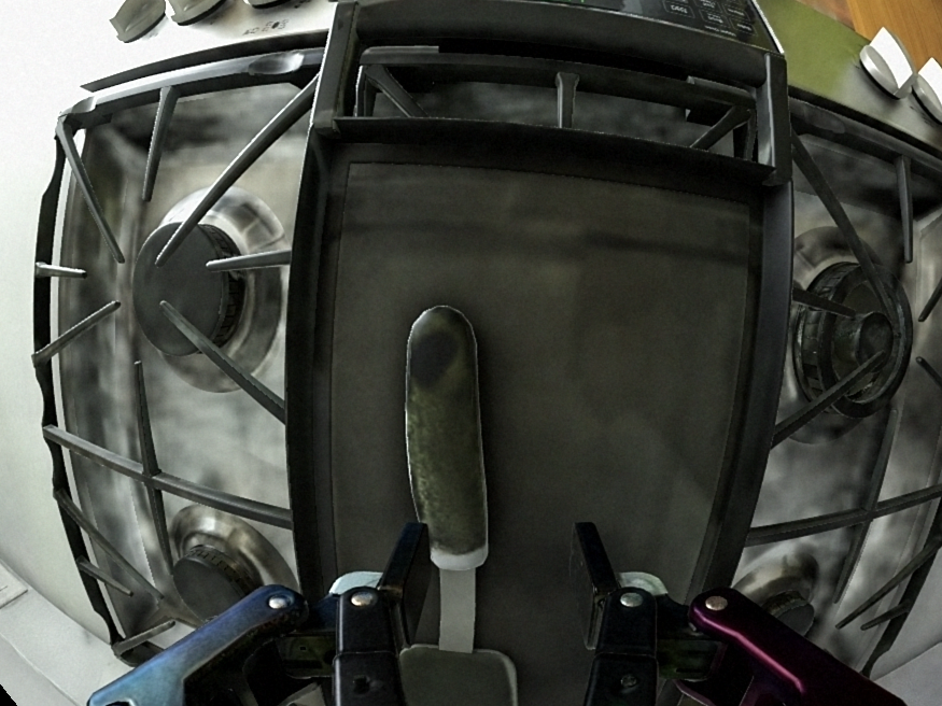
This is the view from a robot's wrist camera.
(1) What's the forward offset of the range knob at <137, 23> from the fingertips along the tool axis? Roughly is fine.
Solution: About 8 centimeters
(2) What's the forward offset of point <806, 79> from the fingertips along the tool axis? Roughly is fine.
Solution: About 9 centimeters
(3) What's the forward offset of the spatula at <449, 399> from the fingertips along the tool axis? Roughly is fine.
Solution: About 4 centimeters
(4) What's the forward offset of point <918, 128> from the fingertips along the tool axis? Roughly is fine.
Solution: About 9 centimeters
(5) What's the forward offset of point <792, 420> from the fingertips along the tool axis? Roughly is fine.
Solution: About 7 centimeters
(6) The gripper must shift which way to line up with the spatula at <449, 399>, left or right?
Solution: Left
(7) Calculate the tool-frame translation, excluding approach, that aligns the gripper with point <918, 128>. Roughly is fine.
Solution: Right 32 centimeters, up 21 centimeters
